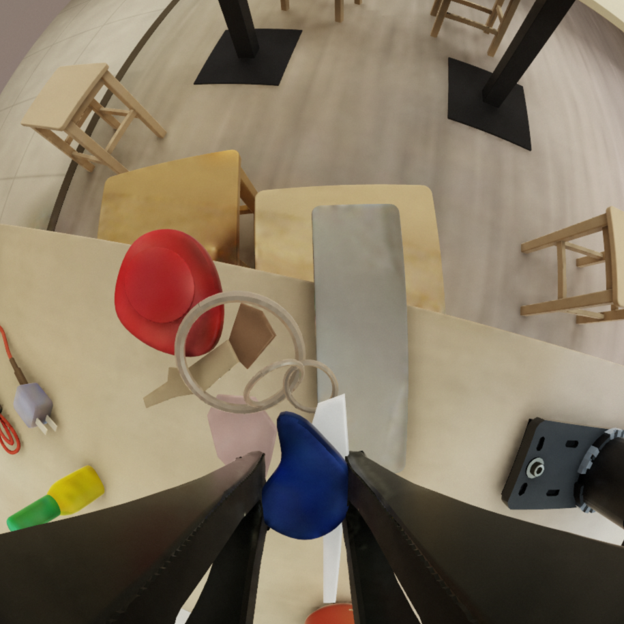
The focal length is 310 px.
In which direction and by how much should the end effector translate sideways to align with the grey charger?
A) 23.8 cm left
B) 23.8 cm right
A
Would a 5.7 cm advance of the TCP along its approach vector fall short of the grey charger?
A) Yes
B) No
A
